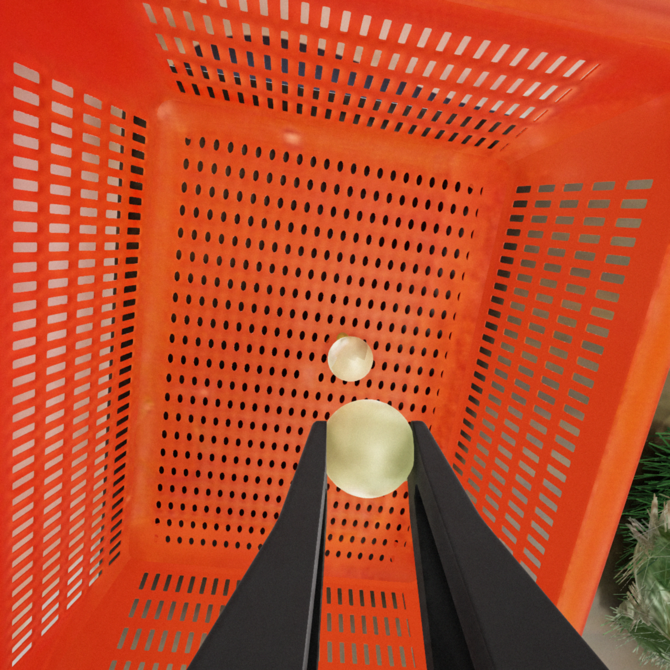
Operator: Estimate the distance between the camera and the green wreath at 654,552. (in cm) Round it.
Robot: 29 centimeters
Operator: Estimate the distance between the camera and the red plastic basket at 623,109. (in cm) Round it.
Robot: 18 centimeters
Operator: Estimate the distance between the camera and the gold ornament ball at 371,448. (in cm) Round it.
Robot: 11 centimeters
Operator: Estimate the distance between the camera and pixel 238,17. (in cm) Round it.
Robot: 16 centimeters
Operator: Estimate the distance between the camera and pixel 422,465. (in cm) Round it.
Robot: 10 centimeters
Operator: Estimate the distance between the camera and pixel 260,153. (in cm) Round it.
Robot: 24 centimeters
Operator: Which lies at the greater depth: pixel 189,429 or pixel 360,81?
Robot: pixel 189,429
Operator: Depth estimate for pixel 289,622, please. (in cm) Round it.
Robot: 7 centimeters
